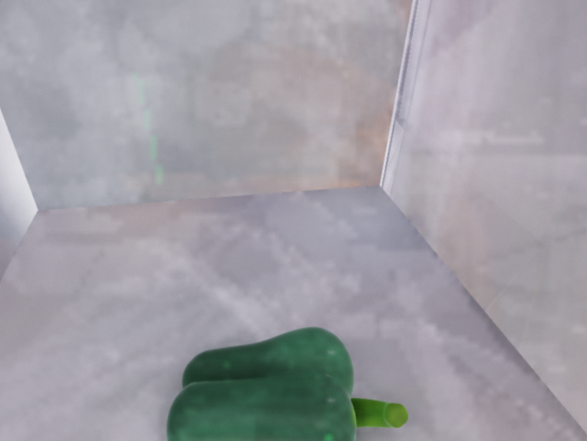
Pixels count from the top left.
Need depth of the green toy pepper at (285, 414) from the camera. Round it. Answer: The green toy pepper at (285, 414) lies at roughly 0.11 meters from the camera.
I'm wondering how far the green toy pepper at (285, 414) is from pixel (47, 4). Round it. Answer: The distance separating pixel (47, 4) and the green toy pepper at (285, 414) is roughly 0.23 meters.
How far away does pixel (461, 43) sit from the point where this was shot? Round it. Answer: The camera is separated from pixel (461, 43) by 0.21 meters.
